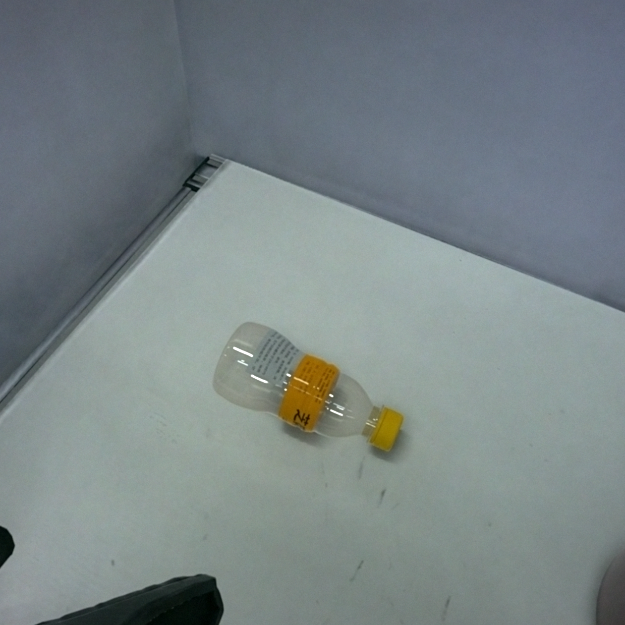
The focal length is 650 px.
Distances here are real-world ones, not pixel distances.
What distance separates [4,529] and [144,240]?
1.519 feet

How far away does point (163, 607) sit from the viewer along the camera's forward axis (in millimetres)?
160

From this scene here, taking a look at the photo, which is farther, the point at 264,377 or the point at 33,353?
the point at 33,353

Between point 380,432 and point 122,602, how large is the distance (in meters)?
0.349

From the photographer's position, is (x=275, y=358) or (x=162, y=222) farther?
(x=162, y=222)

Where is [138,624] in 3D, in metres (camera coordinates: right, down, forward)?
(-0.039, 0.070, 0.146)

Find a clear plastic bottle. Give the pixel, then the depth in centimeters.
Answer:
(256, 354), 48.8 centimeters

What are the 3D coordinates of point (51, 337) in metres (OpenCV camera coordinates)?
(-0.237, 0.023, 0.587)

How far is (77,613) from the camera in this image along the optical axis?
5.66 inches

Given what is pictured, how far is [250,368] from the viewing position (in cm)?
48.5

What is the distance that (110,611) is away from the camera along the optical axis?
5.77 inches

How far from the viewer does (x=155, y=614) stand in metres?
0.156

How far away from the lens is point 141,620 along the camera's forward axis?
147 millimetres

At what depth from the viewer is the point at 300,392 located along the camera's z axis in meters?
0.485

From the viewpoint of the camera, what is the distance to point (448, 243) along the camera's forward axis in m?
0.667

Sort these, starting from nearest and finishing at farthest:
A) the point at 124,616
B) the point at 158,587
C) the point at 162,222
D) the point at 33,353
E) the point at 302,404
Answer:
the point at 124,616 → the point at 158,587 → the point at 302,404 → the point at 33,353 → the point at 162,222

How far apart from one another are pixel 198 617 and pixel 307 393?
11.96 inches

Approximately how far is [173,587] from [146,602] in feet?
0.055
